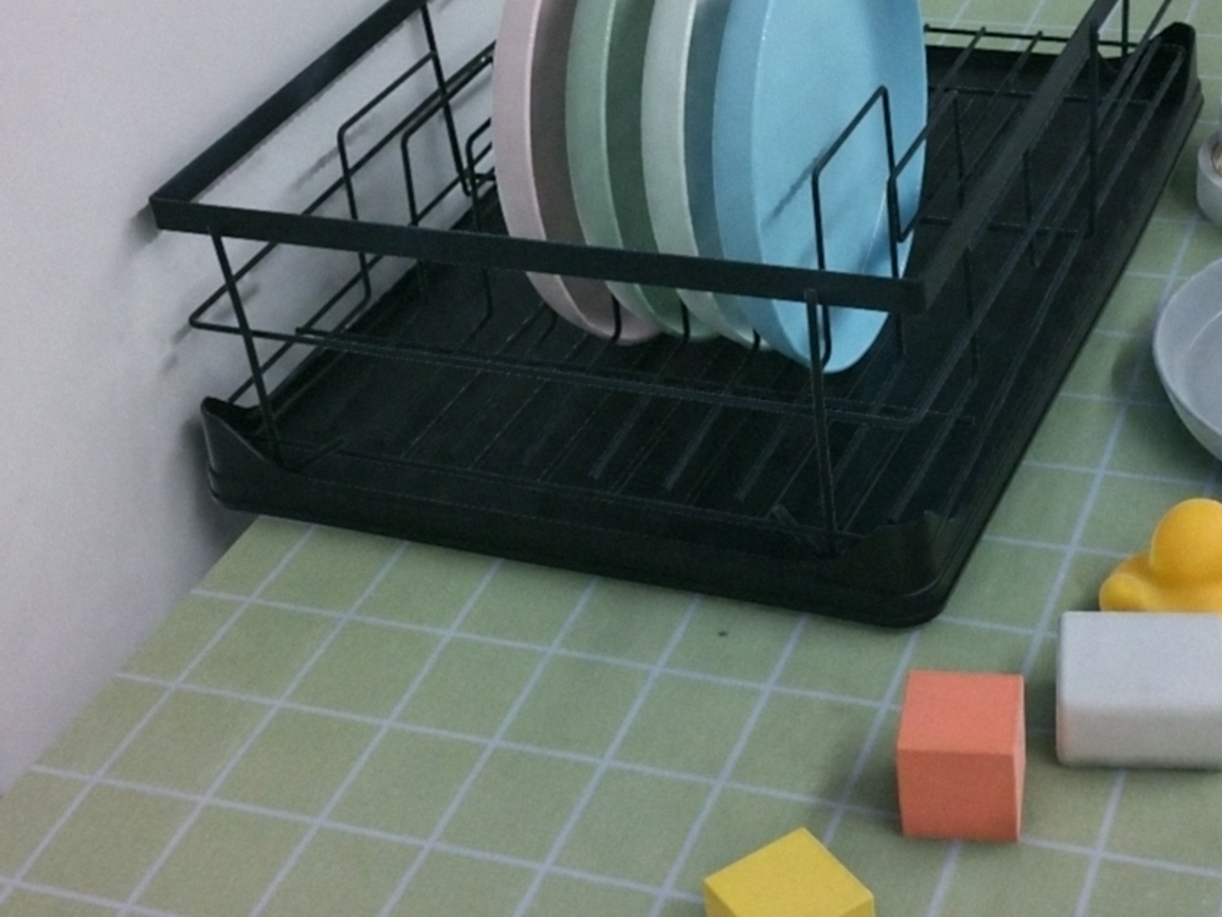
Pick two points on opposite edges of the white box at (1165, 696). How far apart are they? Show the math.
True size ~ 4.9 cm
Edge pixels: (1164, 766), (1167, 613)
Size in pixels = sqrt((1167 - 1164)**2 + (766 - 613)**2) = 153 px
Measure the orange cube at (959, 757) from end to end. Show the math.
True size ~ 4.9 cm
Edge pixels: (956, 839), (963, 673)
Size in pixels = sqrt((963 - 956)**2 + (839 - 673)**2) = 166 px
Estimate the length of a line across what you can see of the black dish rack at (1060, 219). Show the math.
True size ~ 39.5 cm
Edge pixels: (149, 201), (1142, 238)
Size in pixels = sqrt((1142 - 149)**2 + (238 - 201)**2) = 994 px
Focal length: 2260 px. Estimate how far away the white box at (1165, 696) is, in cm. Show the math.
Distance from the camera = focal length * true size / size in pixels = 2260 * 4.9 / 153 = 72.4 cm
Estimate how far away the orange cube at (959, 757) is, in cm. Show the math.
Distance from the camera = focal length * true size / size in pixels = 2260 * 4.9 / 166 = 66.7 cm
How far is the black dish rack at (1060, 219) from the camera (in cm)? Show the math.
Distance from the camera = focal length * true size / size in pixels = 2260 * 39.5 / 994 = 89.8 cm
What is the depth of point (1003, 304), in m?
0.905
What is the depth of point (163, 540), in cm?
85.2
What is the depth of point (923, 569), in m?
0.746
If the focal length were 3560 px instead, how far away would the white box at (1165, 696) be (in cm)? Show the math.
Distance from the camera = focal length * true size / size in pixels = 3560 * 4.9 / 153 = 114.0 cm
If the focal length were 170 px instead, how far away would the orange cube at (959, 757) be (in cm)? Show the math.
Distance from the camera = focal length * true size / size in pixels = 170 * 4.9 / 166 = 5.0 cm
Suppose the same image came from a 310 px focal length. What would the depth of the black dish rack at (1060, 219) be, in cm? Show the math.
Distance from the camera = focal length * true size / size in pixels = 310 * 39.5 / 994 = 12.3 cm
